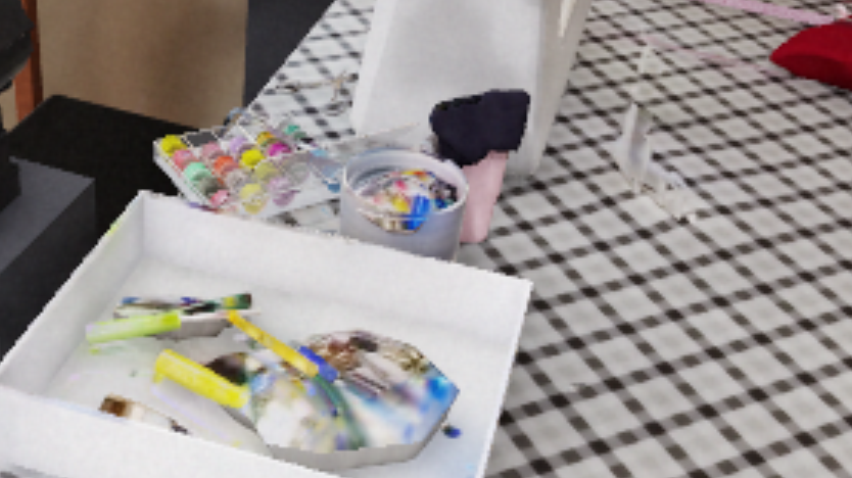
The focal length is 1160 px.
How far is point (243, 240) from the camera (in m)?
0.759
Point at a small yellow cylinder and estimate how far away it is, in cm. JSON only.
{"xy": [200, 381], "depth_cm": 67.5}
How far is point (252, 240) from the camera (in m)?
0.757
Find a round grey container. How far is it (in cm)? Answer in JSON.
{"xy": [445, 243], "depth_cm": 74.4}
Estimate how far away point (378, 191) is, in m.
0.742
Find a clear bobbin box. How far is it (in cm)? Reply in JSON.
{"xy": [314, 160], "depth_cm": 78.0}
